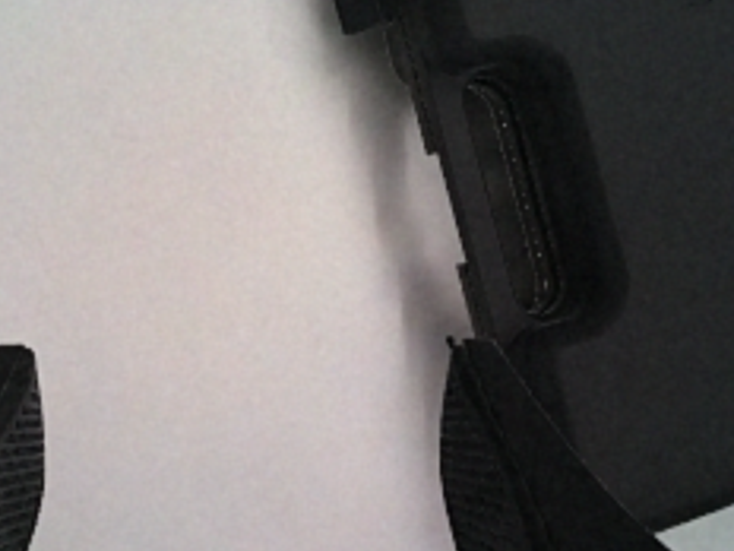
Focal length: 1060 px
Prompt: Estimate how far from the lens the surface at (166,454) is.
Options: 72 centimeters | 130 centimeters | 40 centimeters
Response: 40 centimeters

Prompt: Estimate how far from the lens the surface at (498,460) is.
Options: 13 centimeters | 9 centimeters | 6 centimeters
Response: 13 centimeters

Prompt: Estimate how far from the lens the surface at (454,410) is.
Options: 11 centimeters | 5 centimeters | 15 centimeters | 8 centimeters
Response: 15 centimeters

Prompt: Estimate how far from the lens the surface at (197,429) is.
Options: 61 centimeters | 40 centimeters
Response: 40 centimeters

Prompt: Estimate how far from the lens the surface at (678,505) is.
Options: 40 centimeters | 24 centimeters
Response: 40 centimeters

